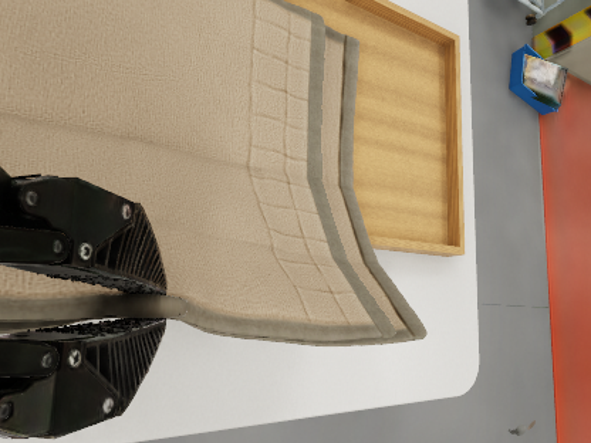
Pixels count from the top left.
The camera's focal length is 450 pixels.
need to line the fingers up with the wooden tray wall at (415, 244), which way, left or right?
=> right
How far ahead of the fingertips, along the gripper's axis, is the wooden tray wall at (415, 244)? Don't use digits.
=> two hundred sixty-six millimetres
